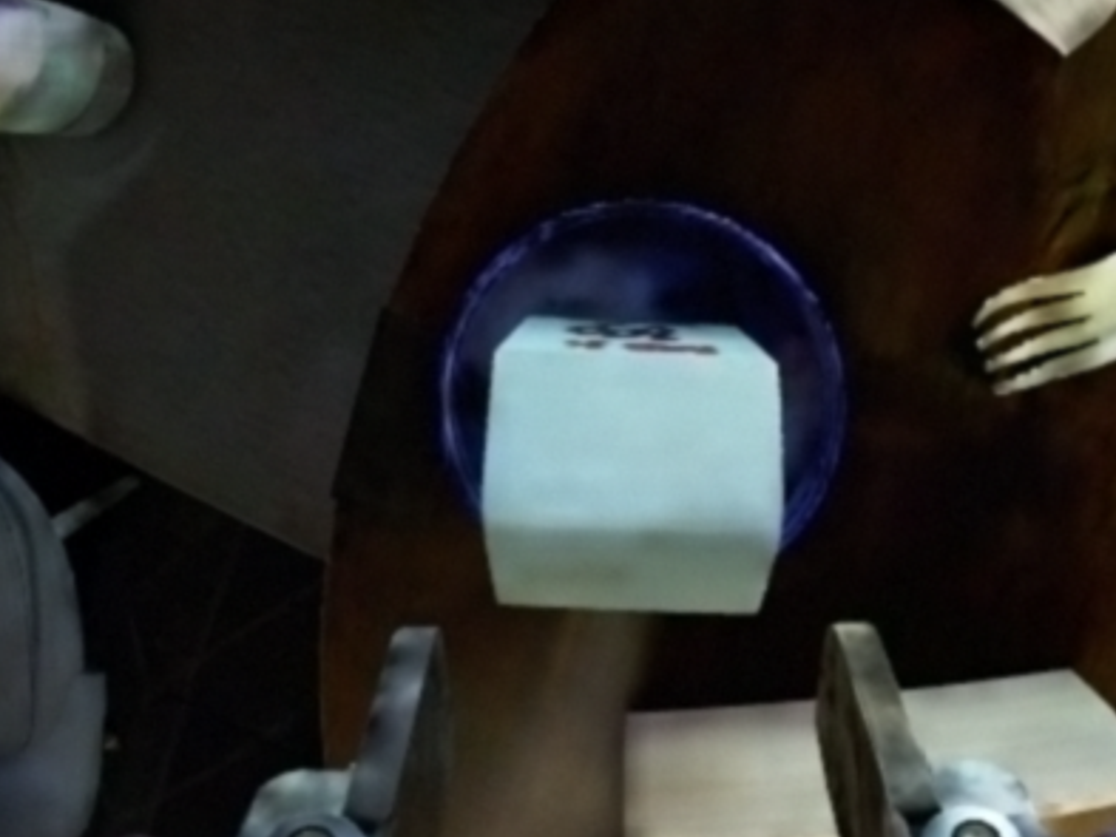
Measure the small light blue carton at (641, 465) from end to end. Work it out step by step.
Actual span ≈ 5.1 cm
Edge pixels: (485, 459), (783, 471)
Span in pixels = √((783 − 485)² + (471 − 459)²) = 298 px
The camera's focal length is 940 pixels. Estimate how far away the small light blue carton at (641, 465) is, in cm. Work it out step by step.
Depth = focal length × actual span ÷ span in pixels = 940 × 5.1 ÷ 298 = 16.1 cm
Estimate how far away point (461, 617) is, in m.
0.241
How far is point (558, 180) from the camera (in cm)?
21.7
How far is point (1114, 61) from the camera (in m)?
0.208
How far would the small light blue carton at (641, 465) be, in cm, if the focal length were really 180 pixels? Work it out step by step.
Depth = focal length × actual span ÷ span in pixels = 180 × 5.1 ÷ 298 = 3.1 cm
